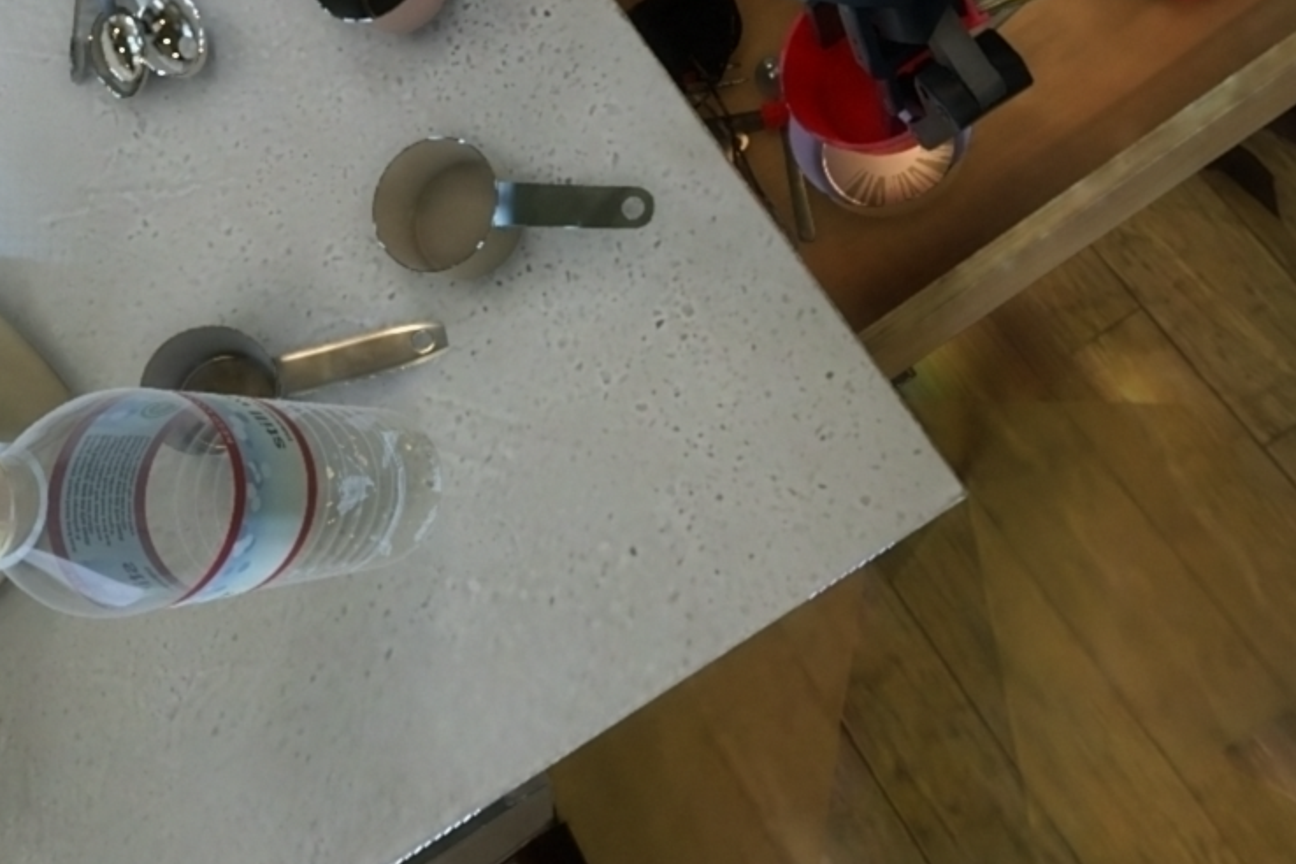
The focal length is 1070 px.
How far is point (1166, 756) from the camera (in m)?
1.109
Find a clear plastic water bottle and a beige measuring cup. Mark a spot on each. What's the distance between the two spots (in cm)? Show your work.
Clear plastic water bottle: pixel (208, 476), depth ≈ 28.7 cm
Beige measuring cup: pixel (429, 215), depth ≈ 45.3 cm
Gap in the image plane ≈ 8.6 cm
Depth gap = 45.3 − 28.7 = 16.6 cm
Straight-line distance = √(gap in the image plane² + depth gap²) = √(8.6² + 16.6²) = 18.7 cm
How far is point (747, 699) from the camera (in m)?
1.256
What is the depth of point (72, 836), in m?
0.454
